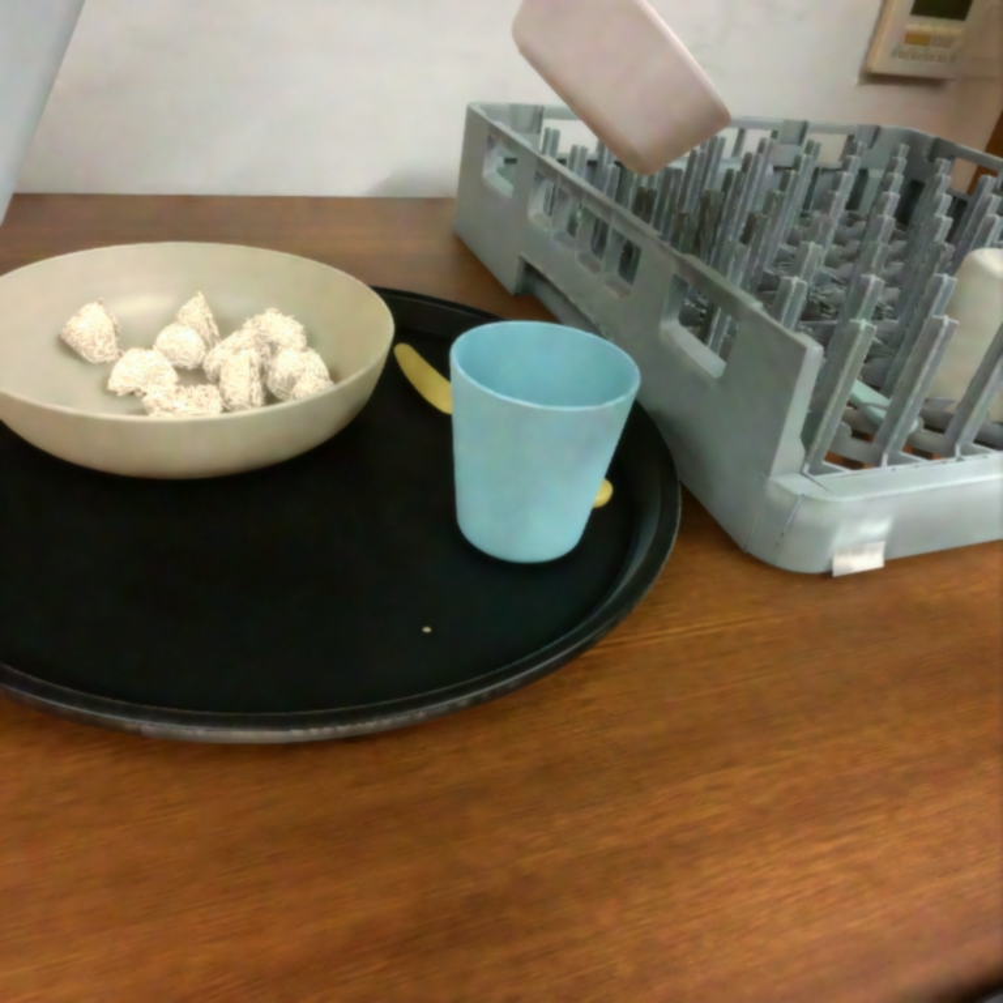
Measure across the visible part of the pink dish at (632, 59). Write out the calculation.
Physical span ~ 5.2 cm
Edges: (573, 111), (667, 26)
Span in the image = sqrt((667 - 573)**2 + (111 - 26)**2) = 127 px
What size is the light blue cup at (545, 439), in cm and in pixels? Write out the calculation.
Physical span ~ 10.4 cm
Edges: (545, 322), (545, 561)
Span in the image = 561 - 322 = 239 px
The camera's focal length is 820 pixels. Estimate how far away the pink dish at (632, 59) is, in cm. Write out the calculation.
Distance from the camera = focal length * physical span / span in the image = 820 * 5.2 / 127 = 33.6 cm
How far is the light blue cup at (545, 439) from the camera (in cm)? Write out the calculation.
Distance from the camera = focal length * physical span / span in the image = 820 * 10.4 / 239 = 35.7 cm
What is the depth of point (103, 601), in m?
0.31
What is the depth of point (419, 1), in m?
0.69
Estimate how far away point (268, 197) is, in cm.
73.6
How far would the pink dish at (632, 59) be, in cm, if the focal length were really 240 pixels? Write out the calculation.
Distance from the camera = focal length * physical span / span in the image = 240 * 5.2 / 127 = 9.8 cm
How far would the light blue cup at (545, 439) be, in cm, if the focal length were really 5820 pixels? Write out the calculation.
Distance from the camera = focal length * physical span / span in the image = 5820 * 10.4 / 239 = 253.3 cm
